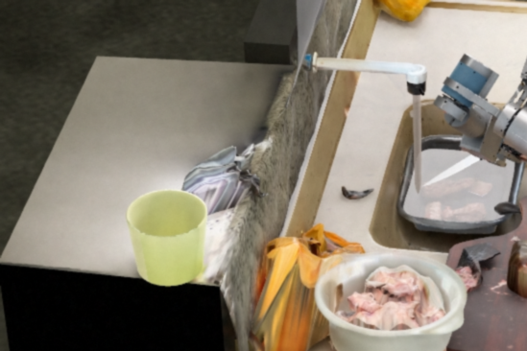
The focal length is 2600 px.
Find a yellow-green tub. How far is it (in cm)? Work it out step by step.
Pixel: (155, 230)
Edges: (166, 189), (166, 285)
Span in pixels = 285 - 189 = 96 px
Actual span ≈ 16.0 cm
Distance from the camera = focal length * actual span / span in pixels = 2600 * 16.0 / 96 = 433.3 cm
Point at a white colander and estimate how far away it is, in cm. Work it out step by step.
Pixel: (395, 344)
Edges: (321, 312), (463, 312)
Span in pixels = 463 - 321 = 142 px
Actual span ≈ 23.8 cm
Distance from the camera = focal length * actual span / span in pixels = 2600 * 23.8 / 142 = 435.8 cm
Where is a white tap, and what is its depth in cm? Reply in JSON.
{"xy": [413, 77], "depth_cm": 473.0}
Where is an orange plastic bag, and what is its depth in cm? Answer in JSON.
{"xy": [281, 297], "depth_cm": 442.1}
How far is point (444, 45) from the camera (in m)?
5.241
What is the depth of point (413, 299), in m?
4.446
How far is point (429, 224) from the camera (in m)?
4.828
